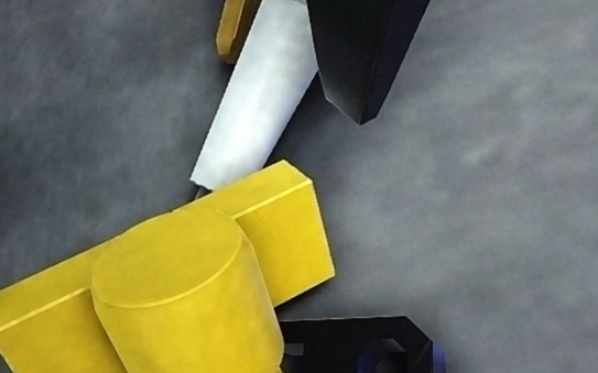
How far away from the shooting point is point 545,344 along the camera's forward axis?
10.5 centimetres

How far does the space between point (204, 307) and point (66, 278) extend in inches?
0.97

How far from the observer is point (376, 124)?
0.438ft

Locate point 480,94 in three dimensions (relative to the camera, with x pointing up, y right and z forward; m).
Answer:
(0.017, 0.033, 0.128)

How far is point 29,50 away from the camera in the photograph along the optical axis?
0.604 ft

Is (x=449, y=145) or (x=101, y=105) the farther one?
(x=101, y=105)

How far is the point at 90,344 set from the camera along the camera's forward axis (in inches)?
3.99

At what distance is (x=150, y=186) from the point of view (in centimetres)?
14.9

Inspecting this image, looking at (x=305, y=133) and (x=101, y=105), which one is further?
(x=101, y=105)

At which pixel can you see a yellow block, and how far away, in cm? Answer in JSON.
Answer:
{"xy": [94, 341], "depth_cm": 10.1}

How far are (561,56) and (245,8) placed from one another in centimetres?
6.5

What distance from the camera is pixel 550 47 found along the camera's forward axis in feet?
0.413

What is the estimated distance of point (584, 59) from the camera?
122mm

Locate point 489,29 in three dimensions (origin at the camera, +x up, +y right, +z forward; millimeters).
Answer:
(29, 36, 132)

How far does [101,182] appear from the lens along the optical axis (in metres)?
0.156

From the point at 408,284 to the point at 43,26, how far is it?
0.124 m

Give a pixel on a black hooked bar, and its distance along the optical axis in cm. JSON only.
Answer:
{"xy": [350, 359], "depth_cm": 10.6}

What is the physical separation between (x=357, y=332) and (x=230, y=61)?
0.232ft
